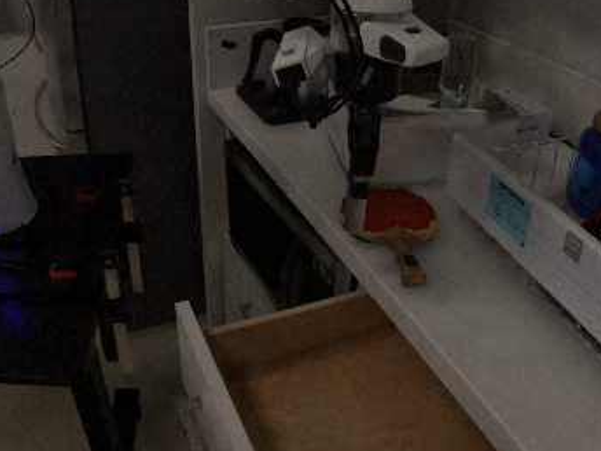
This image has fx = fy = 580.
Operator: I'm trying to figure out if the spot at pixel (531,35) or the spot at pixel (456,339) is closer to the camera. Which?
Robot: spot at pixel (456,339)
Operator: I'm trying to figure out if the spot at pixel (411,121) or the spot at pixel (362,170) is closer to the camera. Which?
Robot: spot at pixel (362,170)
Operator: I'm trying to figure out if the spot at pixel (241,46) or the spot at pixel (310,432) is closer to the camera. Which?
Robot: spot at pixel (310,432)
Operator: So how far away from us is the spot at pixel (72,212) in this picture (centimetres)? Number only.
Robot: 91.5
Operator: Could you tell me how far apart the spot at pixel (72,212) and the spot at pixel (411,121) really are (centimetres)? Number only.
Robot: 58.0
